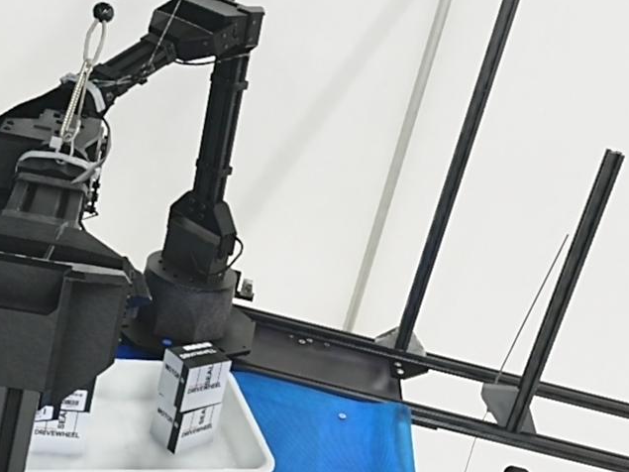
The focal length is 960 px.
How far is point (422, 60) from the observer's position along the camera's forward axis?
5.062 feet

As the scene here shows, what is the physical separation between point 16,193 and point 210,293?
691 mm

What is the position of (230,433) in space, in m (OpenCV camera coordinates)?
(-0.099, 0.232, 1.129)

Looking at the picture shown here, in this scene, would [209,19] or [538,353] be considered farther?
[538,353]

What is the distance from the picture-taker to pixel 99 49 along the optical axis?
0.645m

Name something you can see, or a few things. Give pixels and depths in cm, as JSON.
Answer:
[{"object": "box", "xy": [164, 426], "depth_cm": 108.4}]

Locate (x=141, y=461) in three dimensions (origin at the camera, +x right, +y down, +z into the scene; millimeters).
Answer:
(-190, 247, 1053)

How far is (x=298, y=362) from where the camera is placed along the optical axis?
1366mm

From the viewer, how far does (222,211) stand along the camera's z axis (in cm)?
123.0

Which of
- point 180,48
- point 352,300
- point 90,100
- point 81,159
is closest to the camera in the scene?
point 81,159

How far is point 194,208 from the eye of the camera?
1241 mm

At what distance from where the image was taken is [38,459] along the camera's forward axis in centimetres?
101.0

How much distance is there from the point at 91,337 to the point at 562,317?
92.2 centimetres

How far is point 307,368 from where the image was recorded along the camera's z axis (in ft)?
4.451

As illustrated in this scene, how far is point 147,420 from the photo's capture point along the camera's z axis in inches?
44.38

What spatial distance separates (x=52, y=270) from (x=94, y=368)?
4.6 cm

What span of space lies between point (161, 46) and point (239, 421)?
1.446 ft

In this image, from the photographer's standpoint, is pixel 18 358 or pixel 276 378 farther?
pixel 276 378
